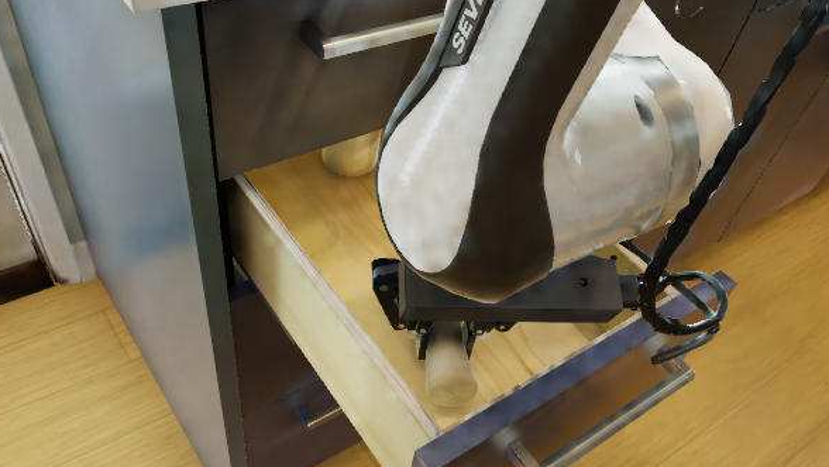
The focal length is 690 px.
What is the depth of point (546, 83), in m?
0.230
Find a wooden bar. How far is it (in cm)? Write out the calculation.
Position in the image: (458, 378)
Opposite edges: (426, 364), (469, 364)
Span in the image = 469 - 426 = 43 px
Real span: about 3.5 cm
Depth = focal length * real span / span in the image = 690 * 3.5 / 43 = 56.2 cm
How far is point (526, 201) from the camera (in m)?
0.264
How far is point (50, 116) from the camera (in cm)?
104.3
